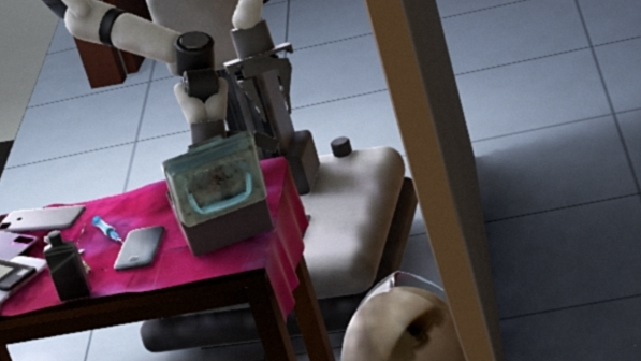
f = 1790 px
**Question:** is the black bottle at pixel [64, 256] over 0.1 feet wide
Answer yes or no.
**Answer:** yes

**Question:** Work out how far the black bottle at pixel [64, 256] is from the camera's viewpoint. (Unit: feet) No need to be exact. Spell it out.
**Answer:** nine feet

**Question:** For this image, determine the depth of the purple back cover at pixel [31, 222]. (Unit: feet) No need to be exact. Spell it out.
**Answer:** ten feet

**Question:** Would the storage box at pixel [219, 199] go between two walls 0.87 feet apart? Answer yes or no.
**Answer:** yes

